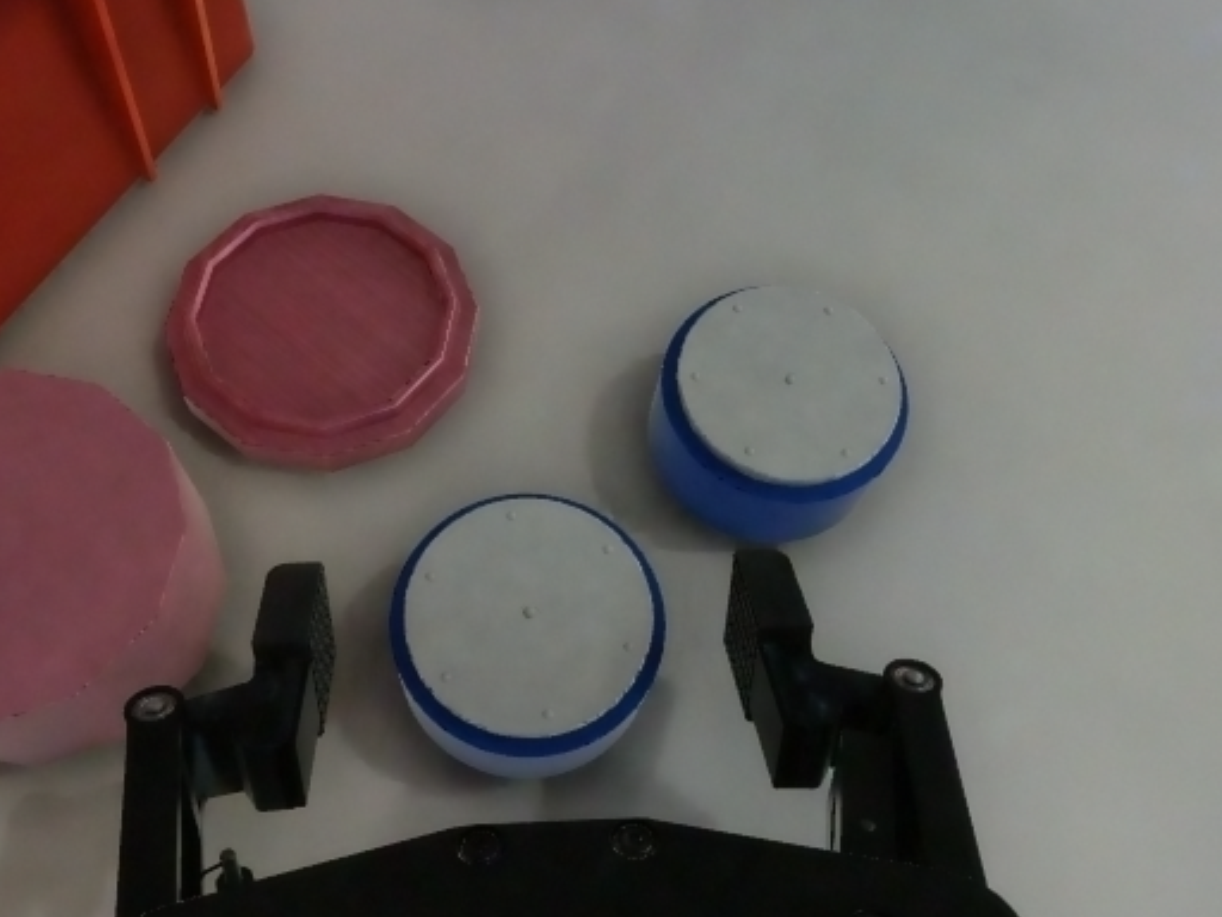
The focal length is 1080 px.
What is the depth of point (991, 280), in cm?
22.7
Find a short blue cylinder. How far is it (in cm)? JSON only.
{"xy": [559, 629], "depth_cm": 16.8}
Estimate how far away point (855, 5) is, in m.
0.257
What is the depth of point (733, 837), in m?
0.114
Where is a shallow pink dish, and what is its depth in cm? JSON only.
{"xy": [294, 378], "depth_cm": 20.3}
